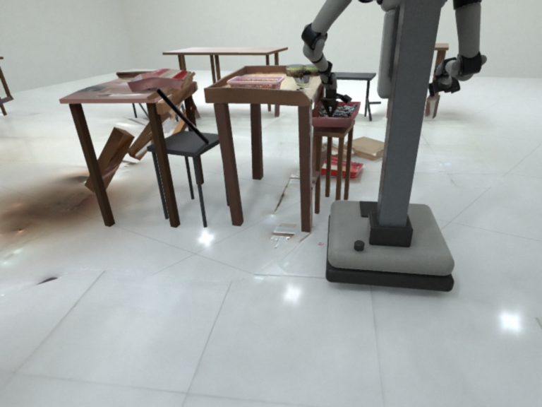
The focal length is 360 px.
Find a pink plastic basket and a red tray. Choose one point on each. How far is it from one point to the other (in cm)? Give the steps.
Pink plastic basket: pixel (238, 83), depth ~ 156.7 cm
Red tray: pixel (319, 121), depth ~ 172.8 cm
Difference across the image ~ 40.1 cm
Depth difference = 172.8 - 156.7 = 16.1 cm
Total distance = sqrt(difference across the image**2 + depth difference**2) = sqrt(40.1**2 + 16.1**2) = 43.2 cm
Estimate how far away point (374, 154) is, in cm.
273.6
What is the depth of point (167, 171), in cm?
180.5
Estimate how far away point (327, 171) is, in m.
2.125
